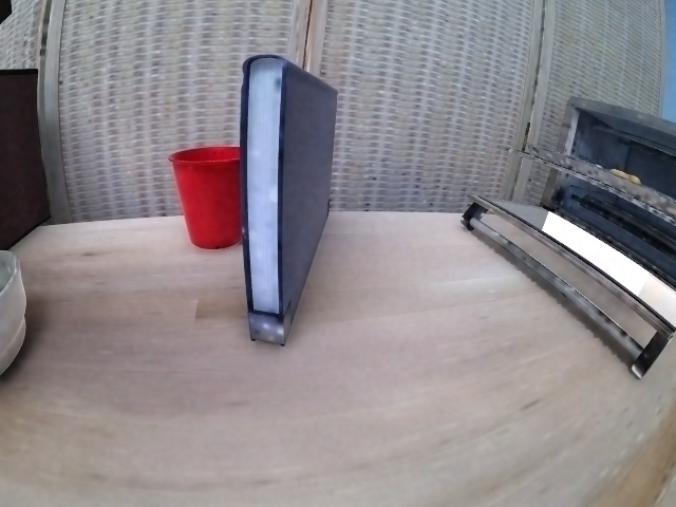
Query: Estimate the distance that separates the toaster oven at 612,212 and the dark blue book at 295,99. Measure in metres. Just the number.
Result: 0.478
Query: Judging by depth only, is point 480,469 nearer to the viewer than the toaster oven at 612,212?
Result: Yes
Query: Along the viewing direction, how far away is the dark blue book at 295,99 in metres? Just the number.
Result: 0.122
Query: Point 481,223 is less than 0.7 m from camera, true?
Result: Yes
